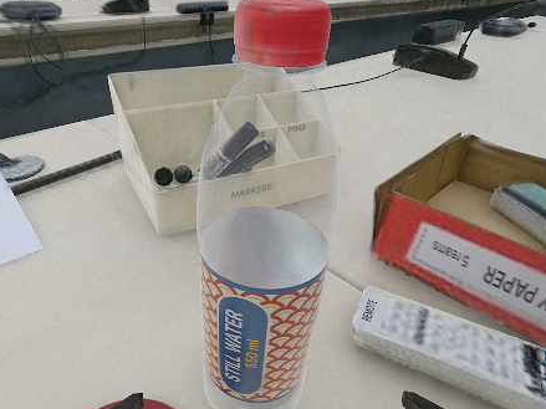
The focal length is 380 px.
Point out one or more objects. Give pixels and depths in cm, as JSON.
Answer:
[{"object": "clear water bottle", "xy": [276, 197], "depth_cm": 13.6}, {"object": "green whiteboard eraser", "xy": [532, 214], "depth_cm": 41.5}, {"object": "white remote control", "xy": [508, 361], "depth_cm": 25.9}]

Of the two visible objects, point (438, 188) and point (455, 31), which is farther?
point (455, 31)

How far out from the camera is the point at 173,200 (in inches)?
13.91

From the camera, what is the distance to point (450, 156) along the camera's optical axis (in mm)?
465

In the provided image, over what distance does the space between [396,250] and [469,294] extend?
0.07 meters

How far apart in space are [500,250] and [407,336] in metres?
0.10

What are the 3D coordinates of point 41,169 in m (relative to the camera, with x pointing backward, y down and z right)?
(-0.462, -0.044, -0.297)

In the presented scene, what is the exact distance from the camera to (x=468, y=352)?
26.2cm

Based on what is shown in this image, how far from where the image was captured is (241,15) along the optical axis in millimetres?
122

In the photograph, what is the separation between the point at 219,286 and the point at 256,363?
49 mm

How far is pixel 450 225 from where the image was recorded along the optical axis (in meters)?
0.32

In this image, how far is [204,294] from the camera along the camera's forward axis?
0.589 ft

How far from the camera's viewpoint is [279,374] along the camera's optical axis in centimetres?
19.3

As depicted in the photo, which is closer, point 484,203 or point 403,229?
point 403,229

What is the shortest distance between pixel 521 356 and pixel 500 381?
31 millimetres

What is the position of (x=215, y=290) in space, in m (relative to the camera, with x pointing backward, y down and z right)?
(-0.168, 0.039, -0.026)

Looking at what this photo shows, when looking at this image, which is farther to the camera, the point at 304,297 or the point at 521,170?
the point at 521,170

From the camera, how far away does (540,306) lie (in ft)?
0.97
